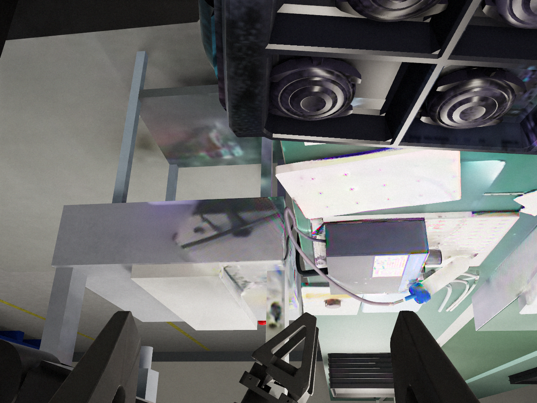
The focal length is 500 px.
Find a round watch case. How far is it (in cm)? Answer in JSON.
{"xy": [325, 79], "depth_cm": 21.8}
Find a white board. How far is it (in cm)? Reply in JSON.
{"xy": [393, 184], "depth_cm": 68.7}
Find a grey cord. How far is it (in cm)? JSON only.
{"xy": [362, 300], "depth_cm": 89.9}
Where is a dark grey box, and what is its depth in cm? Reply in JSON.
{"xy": [382, 245], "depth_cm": 79.0}
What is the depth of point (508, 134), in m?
0.26
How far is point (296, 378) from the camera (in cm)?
51.5
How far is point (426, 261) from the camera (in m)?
0.88
